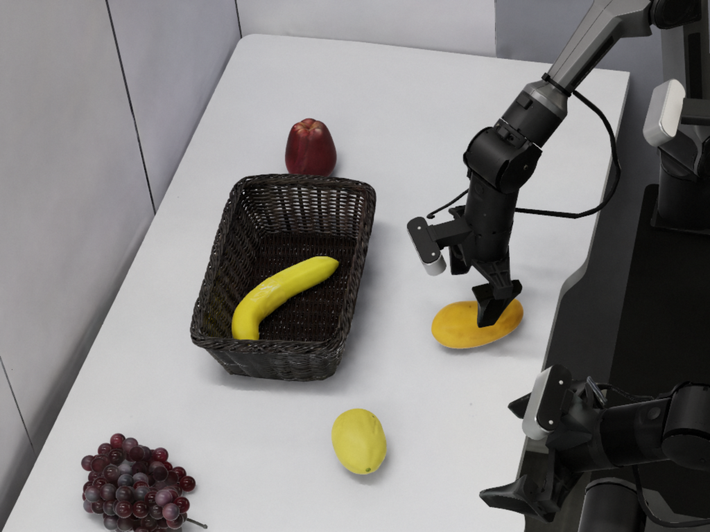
[INFO] the dark red apple at (304, 140) or the lemon at (348, 442) nearer camera: lemon
[INFO] which farther the yellow banana at (243, 316) vs the spot at (469, 9): spot at (469, 9)
[INFO] which nearer the spot at (152, 5) vs the spot at (660, 98): spot at (660, 98)
[INFO] estimated depth of the black basket at (324, 359) (metres): 1.97
[INFO] the spot at (405, 125) or the spot at (200, 401) nearer camera: spot at (200, 401)
[INFO] estimated depth of the spot at (697, 294) (metres): 2.05
[INFO] the spot at (103, 118) distance to camera (metres): 2.05
[INFO] the spot at (152, 5) ↔ the lemon at (348, 442) distance (metres): 0.65
